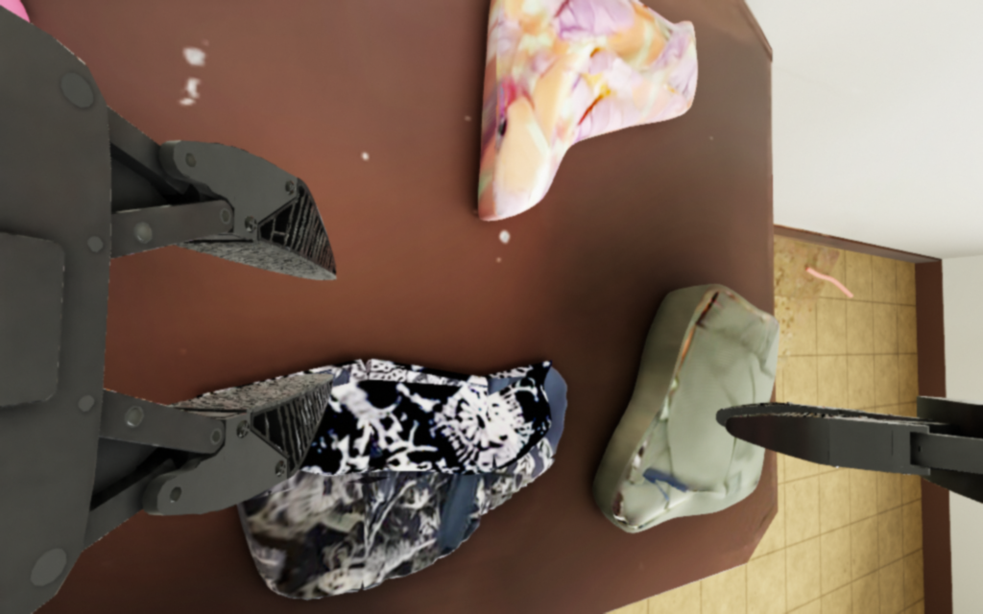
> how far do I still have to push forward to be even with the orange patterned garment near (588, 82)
24.4 centimetres along the approach axis.
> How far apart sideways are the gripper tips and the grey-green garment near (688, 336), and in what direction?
24.4 centimetres to the right, approximately.
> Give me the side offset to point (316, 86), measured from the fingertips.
9.0 centimetres to the left to line up with point (316, 86).
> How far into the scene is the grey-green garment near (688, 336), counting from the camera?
It's roughly 48.6 centimetres from the lens.
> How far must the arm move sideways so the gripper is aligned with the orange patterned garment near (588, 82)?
Estimate: 13.7 centimetres to the right.
